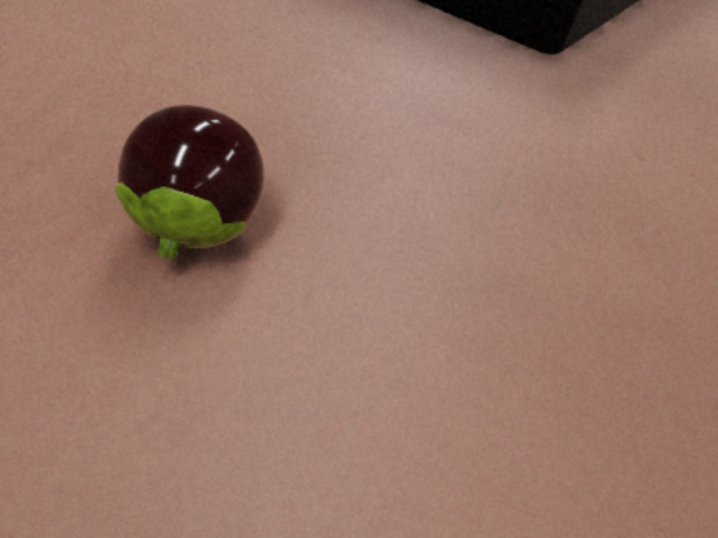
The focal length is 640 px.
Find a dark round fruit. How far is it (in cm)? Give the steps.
Location: (189, 155)
Opposite edges: (157, 111), (223, 243)
Size in pixels = √((223 - 157)² + (243 - 111)²) = 148 px
Real size ≈ 5.8 cm
Distance = focal length · real size / size in pixels = 640 · 5.8 / 148 = 25.1 cm
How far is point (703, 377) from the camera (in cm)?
24.5
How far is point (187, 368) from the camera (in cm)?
23.4
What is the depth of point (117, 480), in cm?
20.2
